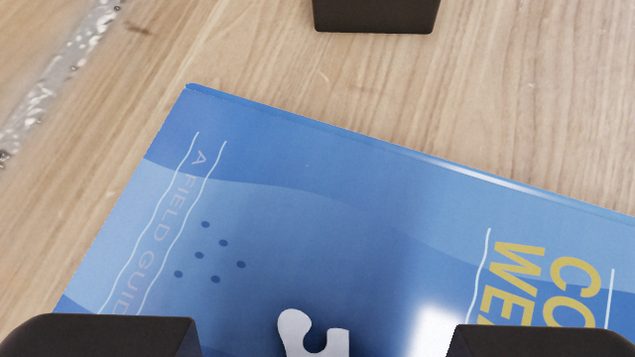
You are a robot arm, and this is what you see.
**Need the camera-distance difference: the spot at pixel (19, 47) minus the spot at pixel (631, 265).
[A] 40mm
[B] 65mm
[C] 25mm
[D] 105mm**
[D] 105mm

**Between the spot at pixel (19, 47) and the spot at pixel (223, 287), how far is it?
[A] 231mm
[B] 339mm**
[A] 231mm

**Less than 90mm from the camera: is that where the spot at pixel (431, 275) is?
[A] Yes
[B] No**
[B] No

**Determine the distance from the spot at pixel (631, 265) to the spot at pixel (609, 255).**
9mm

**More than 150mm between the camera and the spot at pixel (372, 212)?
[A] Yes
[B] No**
[A] Yes

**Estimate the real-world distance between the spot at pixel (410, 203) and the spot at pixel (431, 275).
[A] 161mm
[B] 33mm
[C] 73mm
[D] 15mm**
[B] 33mm

